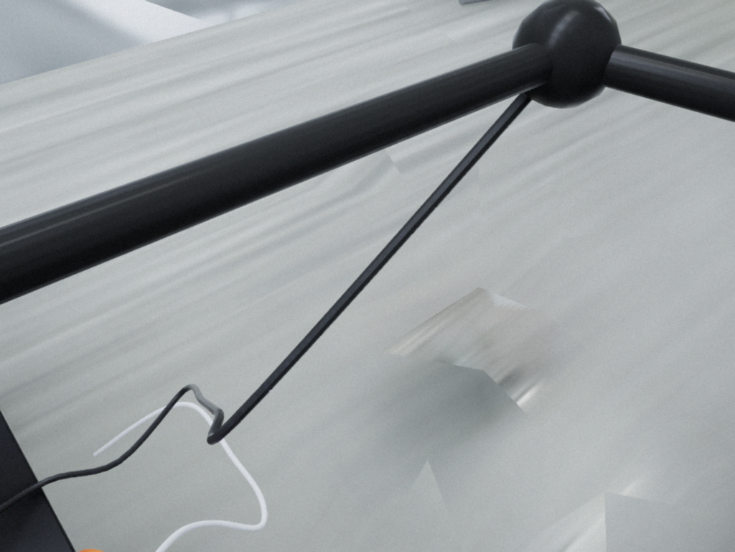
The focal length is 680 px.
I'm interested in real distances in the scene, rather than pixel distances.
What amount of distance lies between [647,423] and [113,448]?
1168 mm

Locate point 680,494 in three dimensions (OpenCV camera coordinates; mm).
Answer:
(664, 463, 1446)

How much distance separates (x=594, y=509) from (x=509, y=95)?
136.3cm

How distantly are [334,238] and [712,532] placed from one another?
110.5cm

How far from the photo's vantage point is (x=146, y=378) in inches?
59.24

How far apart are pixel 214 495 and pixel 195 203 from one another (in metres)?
1.298

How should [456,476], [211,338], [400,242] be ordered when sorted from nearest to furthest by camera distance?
[400,242] < [456,476] < [211,338]

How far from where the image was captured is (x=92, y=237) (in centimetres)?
14.7

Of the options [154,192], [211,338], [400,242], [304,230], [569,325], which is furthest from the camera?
[304,230]

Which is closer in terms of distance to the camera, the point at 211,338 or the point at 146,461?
the point at 146,461

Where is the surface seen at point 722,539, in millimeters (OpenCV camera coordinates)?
(724, 537, 1389)

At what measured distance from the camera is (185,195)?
0.159m

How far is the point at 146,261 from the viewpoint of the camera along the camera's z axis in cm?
172.2

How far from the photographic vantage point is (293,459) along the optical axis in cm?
141.4

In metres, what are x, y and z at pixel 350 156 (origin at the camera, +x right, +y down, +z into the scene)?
(-0.005, -0.033, 0.189)

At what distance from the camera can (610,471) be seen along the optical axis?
4.807ft

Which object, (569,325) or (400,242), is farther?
(569,325)

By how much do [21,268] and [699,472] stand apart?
5.311 feet

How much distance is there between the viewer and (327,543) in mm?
1310

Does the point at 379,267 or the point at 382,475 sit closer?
the point at 379,267

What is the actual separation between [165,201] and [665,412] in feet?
5.360

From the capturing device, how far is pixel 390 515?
4.449 ft

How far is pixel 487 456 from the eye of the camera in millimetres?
1460
